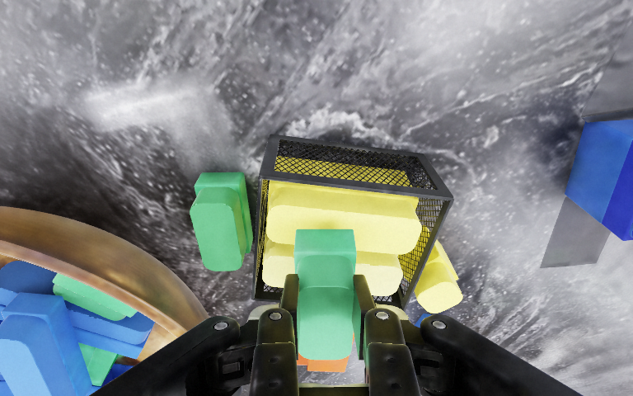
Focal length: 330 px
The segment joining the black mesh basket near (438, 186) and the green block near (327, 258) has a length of 0.08 m.
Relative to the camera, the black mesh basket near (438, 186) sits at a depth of 0.20 m.
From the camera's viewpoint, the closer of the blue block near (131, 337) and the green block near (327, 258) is the green block.
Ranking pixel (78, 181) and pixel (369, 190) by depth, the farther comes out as pixel (78, 181).
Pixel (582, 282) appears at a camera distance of 0.31 m.
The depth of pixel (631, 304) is 0.33 m.
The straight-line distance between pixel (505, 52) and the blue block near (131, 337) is 0.36 m.
